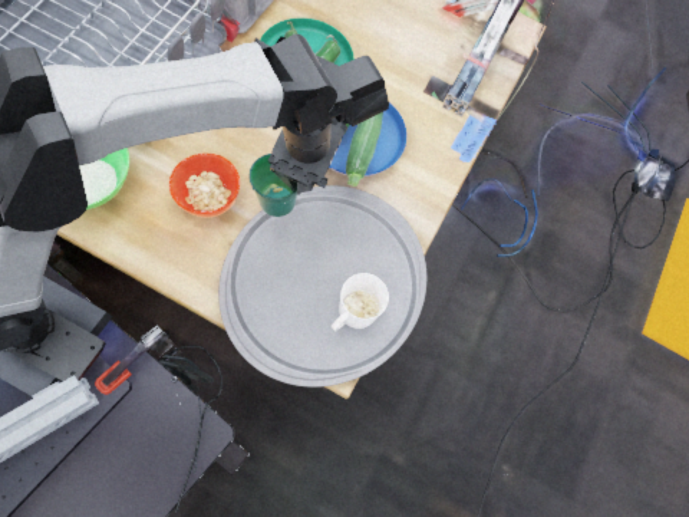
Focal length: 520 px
Is the spot at x=286, y=161 farther from the camera than the green zucchini at x=369, y=135? Write 1 for yes and 0 for no.
Answer: 0
Work out how far the spot at x=342, y=359 is from the camera's viewpoint.
Answer: 0.830 m.
Quick one: depth of the white mug at x=366, y=283?
Answer: 0.830 m.
The spot at x=19, y=217 and the bright green bowl at x=122, y=160: which one is nearer to the camera?
Answer: The spot at x=19, y=217.
Give the depth of the red bowl at x=220, y=165 relative to the camera.
Answer: 0.893 m.
Give me the depth of the spot at x=178, y=180.
Answer: 0.876 m.
The bright green bowl at x=122, y=160 to the red bowl at x=220, y=165, how far?
Answer: 0.154 m.
Report the depth value at the spot at x=26, y=140.
Answer: 0.396 m.
